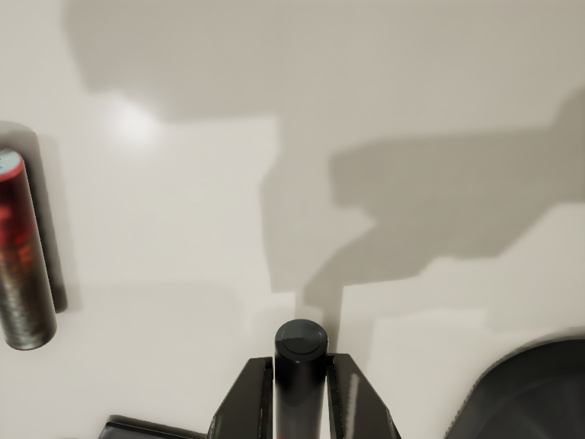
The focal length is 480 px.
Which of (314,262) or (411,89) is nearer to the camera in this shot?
(411,89)

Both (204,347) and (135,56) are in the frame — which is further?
(204,347)

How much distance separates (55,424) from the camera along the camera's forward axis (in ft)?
0.441

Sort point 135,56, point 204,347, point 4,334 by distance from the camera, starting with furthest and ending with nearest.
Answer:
1. point 204,347
2. point 4,334
3. point 135,56

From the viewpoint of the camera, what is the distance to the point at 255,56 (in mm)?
75

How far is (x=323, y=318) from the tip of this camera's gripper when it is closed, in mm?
17

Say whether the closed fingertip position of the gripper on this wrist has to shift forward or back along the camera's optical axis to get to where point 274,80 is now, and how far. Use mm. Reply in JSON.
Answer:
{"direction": "back", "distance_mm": 21}

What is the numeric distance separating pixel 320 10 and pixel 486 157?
0.041 meters

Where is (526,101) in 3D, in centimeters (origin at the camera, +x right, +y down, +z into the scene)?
(4.0, -2.0, 8.2)

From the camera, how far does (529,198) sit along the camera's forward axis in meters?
0.095

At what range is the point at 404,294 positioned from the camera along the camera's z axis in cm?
11.0

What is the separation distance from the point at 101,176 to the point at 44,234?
0.063 feet

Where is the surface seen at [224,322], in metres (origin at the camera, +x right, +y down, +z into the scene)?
(-0.016, 0.024, 0.112)

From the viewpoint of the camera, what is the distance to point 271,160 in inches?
3.41

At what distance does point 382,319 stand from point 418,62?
0.204 ft

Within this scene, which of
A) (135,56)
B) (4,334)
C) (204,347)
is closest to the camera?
(135,56)

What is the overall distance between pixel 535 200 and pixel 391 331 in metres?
0.046

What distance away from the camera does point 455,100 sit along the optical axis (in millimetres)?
82

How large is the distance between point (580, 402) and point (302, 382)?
0.073 meters

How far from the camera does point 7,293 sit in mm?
89

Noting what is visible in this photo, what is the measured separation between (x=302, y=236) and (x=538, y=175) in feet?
0.155

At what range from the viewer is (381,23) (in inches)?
2.88

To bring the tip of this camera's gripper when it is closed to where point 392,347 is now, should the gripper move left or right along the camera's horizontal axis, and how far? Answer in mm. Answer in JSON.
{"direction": "right", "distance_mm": 23}

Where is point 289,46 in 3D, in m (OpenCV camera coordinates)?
(0.000, -0.027, 0.074)

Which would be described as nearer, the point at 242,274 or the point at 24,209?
the point at 24,209

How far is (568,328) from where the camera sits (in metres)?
0.121

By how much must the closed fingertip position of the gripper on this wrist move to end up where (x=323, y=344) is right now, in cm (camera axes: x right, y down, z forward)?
(0.4, -0.7, -1.0)
